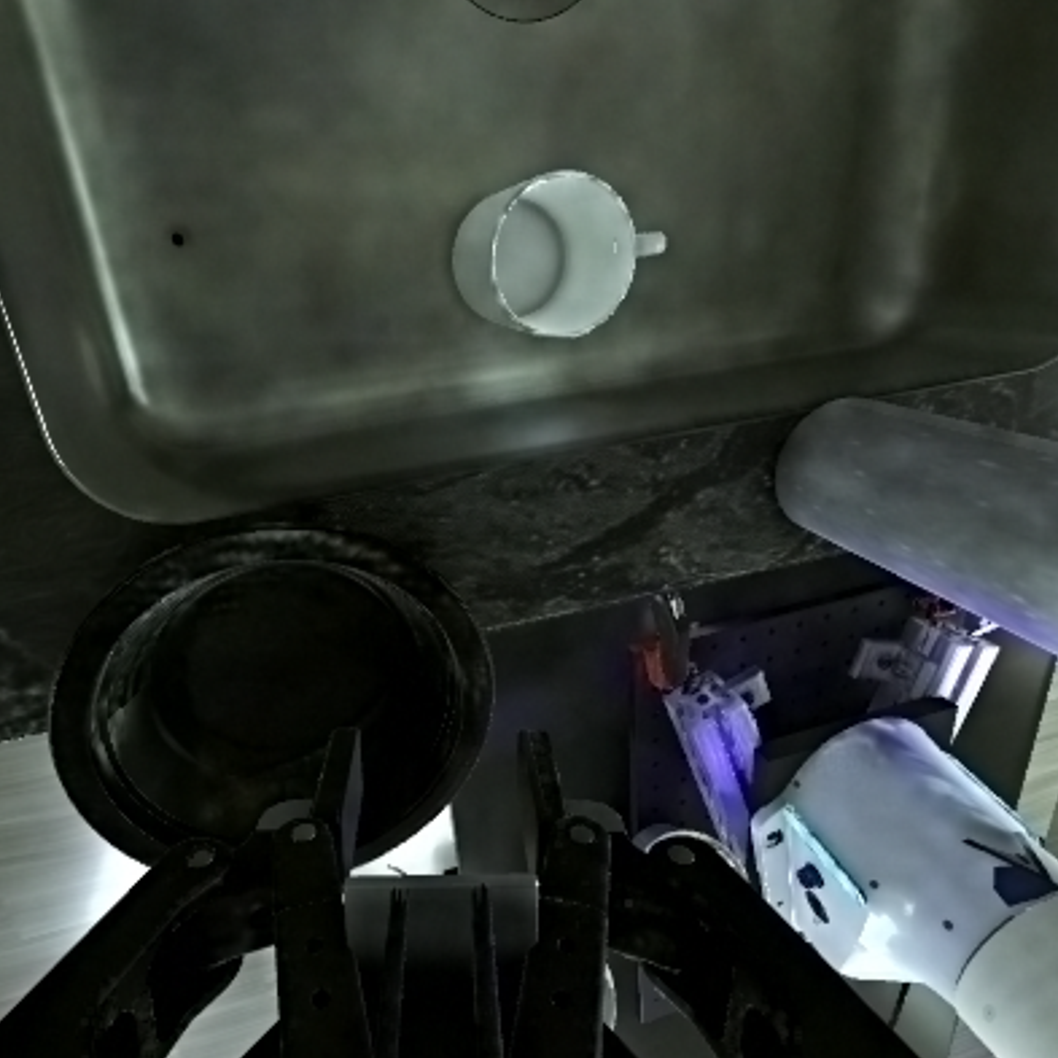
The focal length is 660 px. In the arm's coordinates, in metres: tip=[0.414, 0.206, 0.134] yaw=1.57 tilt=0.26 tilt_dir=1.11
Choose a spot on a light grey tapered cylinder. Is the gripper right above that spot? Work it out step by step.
Light grey tapered cylinder: at (1032, 563)
Where the gripper would land: (384, 583)
Gap right in the picture ≈ 0.201 m
Gap up in the picture ≈ 0.034 m
Picture right, in the arm's axes = (cos(yaw), sin(yaw)) = (cos(1.57), sin(1.57)) = (0.001, 1.000)
Picture up, in the arm's axes = (-sin(yaw), cos(yaw)) = (-1.000, 0.001)
Move = gap right × picture right + gap up × picture up = 0.201 × (0.001, 1.000) + 0.034 × (-1.000, 0.001) = (-0.034, 0.201) m
New position = tip + move = (0.414, 0.206) + (-0.034, 0.201) = (0.380, 0.407) m
Distance to move = √((-0.034)² + 0.201²) = 0.204 m
Lined up (within 0.02 m)? 0.204 ≥ 0.02, so no
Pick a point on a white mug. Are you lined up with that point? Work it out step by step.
White mug: at (561, 267)
Where the gripper would land: (384, 583)
Gap right in the picture ≈ 0.139 m
Gap up in the picture ≈ 0.125 m
Picture right, in the arm's axes = (cos(yaw), sin(yaw)) = (cos(1.57), sin(1.57)) = (0.001, 1.000)
Picture up, in the arm's axes = (-sin(yaw), cos(yaw)) = (-1.000, 0.001)
Move = gap right × picture right + gap up × picture up = 0.139 × (0.001, 1.000) + 0.125 × (-1.000, 0.001) = (-0.125, 0.139) m
New position = tip + move = (0.414, 0.206) + (-0.125, 0.139) = (0.289, 0.345) m
Distance to move = √((-0.125)² + 0.139²) = 0.187 m
Lined up (within 0.02 m)? 0.187 ≥ 0.02, so no
